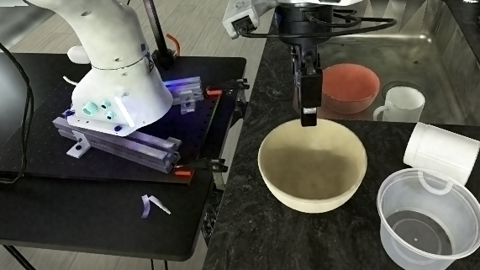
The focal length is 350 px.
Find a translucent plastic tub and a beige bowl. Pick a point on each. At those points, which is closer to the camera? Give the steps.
Translucent plastic tub: pixel (427, 198), depth: about 46.2 cm
Beige bowl: pixel (333, 159), depth: about 53.5 cm
Compare the depths: 46.2 < 53.5
Closer to the camera: translucent plastic tub
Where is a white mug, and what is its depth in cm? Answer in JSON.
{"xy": [397, 97], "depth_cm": 79.2}
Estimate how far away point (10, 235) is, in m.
0.622
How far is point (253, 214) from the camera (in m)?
0.493
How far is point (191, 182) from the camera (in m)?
0.692
